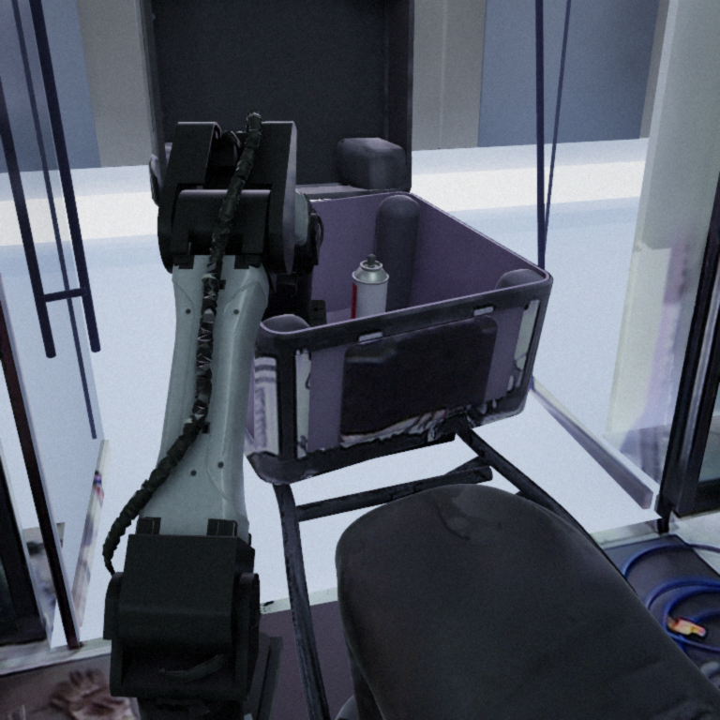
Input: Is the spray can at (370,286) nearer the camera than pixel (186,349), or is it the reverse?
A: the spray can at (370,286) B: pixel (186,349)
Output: B
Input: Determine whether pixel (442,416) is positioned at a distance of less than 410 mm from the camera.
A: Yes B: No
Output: B
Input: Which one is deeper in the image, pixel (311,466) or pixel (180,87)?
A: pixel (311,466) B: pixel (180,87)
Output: B
